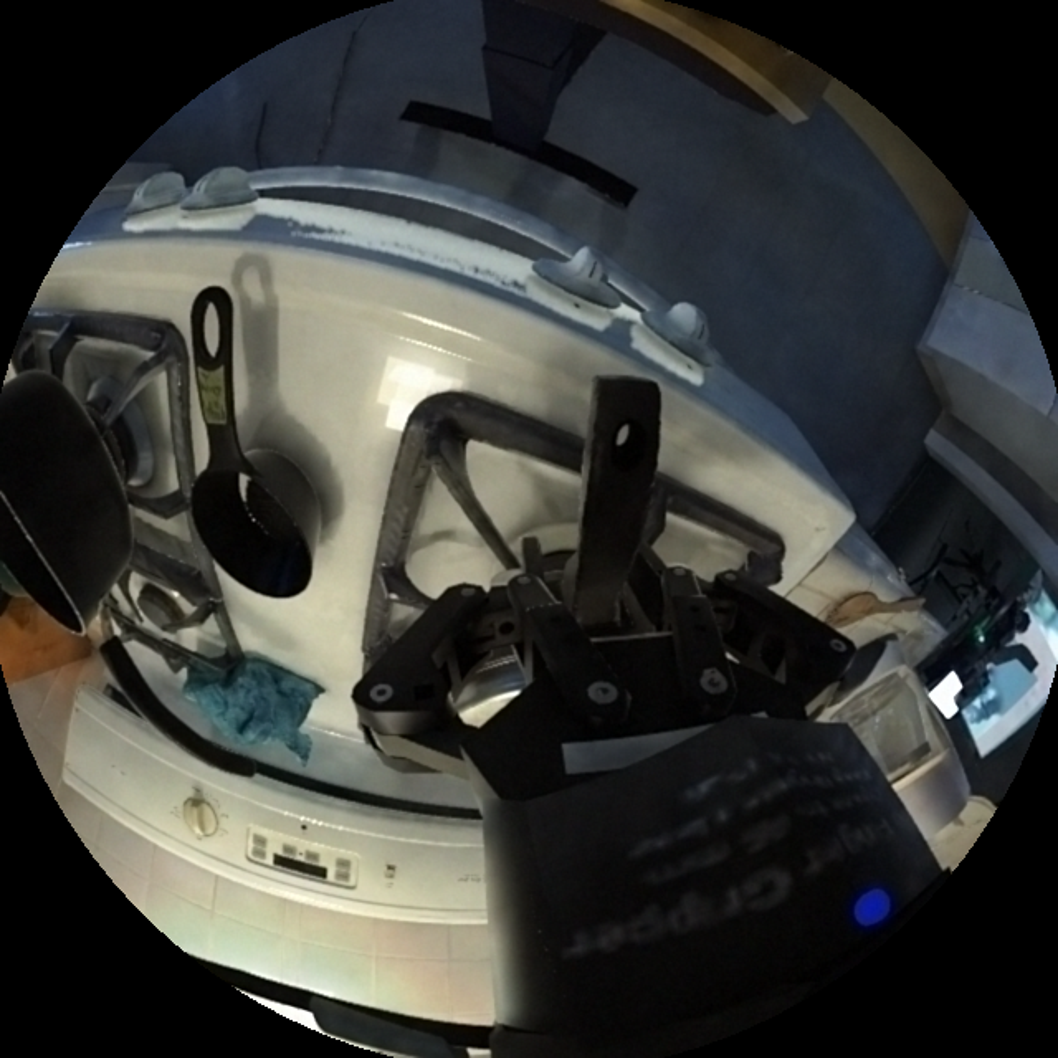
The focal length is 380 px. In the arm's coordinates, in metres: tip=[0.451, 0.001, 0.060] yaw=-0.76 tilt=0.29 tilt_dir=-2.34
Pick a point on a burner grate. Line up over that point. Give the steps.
Burner grate: at (503, 428)
Going straight down, the gripper lands at: (565, 479)
Gap right in the image ≈ -0.034 m
Gap up in the image ≈ 0.049 m
Image right, in the arm's axes = (cos(yaw), sin(yaw)) = (cos(-0.76), sin(-0.76)) = (0.725, -0.689)
Image up, in the arm's axes = (-sin(yaw), cos(yaw)) = (0.689, 0.725)
Move = gap right × image right + gap up × image up = -0.034 × (0.725, -0.689) + 0.049 × (0.689, 0.725) = (0.009, 0.059) m
Goal = tip + move = (0.451, 0.001) + (0.009, 0.059) = (0.460, 0.060) m
Length of the move = √(0.009² + 0.059²) = 0.060 m
Lined up to begin with (within 0.02 m)? 0.060 ≥ 0.02, so no
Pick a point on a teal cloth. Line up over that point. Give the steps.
Teal cloth: at (257, 714)
Going straight down, the gripper lands at: (565, 479)
Gap right in the image ≈ -0.288 m
Gap up in the image ≈ -0.185 m
Image right, in the arm's axes = (cos(yaw), sin(yaw)) = (cos(-0.76), sin(-0.76)) = (0.725, -0.689)
Image up, in the arm's axes = (-sin(yaw), cos(yaw)) = (0.689, 0.725)
Move = gap right × image right + gap up × image up = -0.288 × (0.725, -0.689) + (-0.185) × (0.689, 0.725) = (-0.336, 0.064) m
Goal = tip + move = (0.451, 0.001) + (-0.336, 0.064) = (0.115, 0.065) m
Length of the move = √((-0.336)² + 0.064²) = 0.342 m
Lined up to begin with (within 0.02 m)? 0.342 ≥ 0.02, so no
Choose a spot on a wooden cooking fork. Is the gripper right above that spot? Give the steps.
Wooden cooking fork: at (850, 610)
Going straight down, the gripper lands at: (565, 479)
Gap right in the image ≈ 0.316 m
Gap up in the image ≈ -0.133 m
Image right, in the arm's axes = (cos(yaw), sin(yaw)) = (cos(-0.76), sin(-0.76)) = (0.725, -0.689)
Image up, in the arm's axes = (-sin(yaw), cos(yaw)) = (0.689, 0.725)
Move = gap right × image right + gap up × image up = 0.316 × (0.725, -0.689) + (-0.133) × (0.689, 0.725) = (0.137, -0.314) m
Goal = tip + move = (0.451, 0.001) + (0.137, -0.314) = (0.588, -0.313) m
Length of the move = √(0.137² + (-0.314)²) = 0.343 m
Lined up (within 0.02 m)? 0.343 ≥ 0.02, so no
